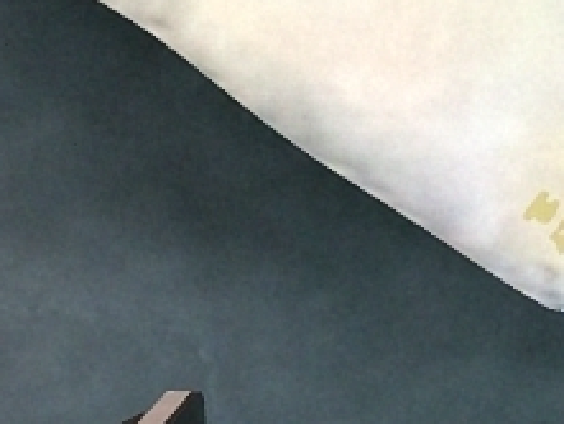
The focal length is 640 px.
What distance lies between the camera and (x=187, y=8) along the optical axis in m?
0.146

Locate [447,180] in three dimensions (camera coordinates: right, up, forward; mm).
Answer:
(36, 7, 135)

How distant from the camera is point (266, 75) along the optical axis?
0.143m

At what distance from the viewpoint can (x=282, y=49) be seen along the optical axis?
5.51 inches

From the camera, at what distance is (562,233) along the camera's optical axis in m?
0.132

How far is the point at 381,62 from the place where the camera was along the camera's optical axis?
13.5 centimetres

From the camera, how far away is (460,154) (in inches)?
5.25

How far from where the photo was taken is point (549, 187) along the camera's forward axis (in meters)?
0.131

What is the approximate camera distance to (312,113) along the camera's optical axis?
14.3 cm

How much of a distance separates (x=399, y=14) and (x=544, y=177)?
0.046 metres

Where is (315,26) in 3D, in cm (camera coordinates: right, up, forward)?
(0.8, 3.8, 13.7)

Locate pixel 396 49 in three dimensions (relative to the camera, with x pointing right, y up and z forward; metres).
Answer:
(0.025, 0.033, 0.134)

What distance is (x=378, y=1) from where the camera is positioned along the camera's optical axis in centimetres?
13.4
